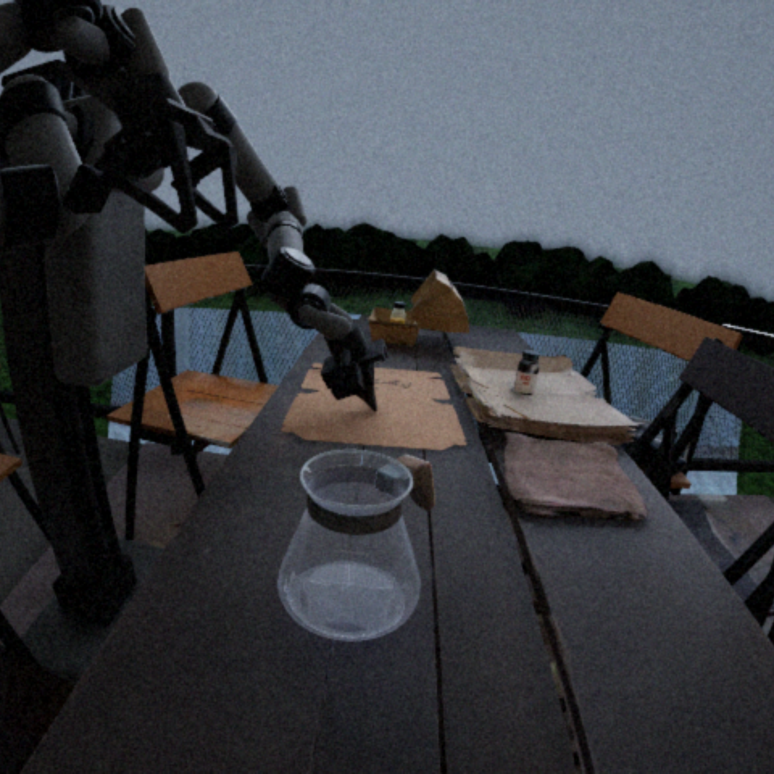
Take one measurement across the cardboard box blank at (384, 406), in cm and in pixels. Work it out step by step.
Real size ≈ 27.5 cm
Edge pixels: (293, 400), (456, 412)
Apparent size = √((456 - 293)² + (412 - 400)²) = 163 px
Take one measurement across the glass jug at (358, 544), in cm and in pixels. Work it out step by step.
Real size ≈ 9.5 cm
Edge pixels: (293, 534), (414, 554)
Apparent size = √((414 - 293)² + (554 - 534)²) = 123 px
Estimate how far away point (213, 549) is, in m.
0.425
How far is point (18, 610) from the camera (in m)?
0.955
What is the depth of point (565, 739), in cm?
24.7
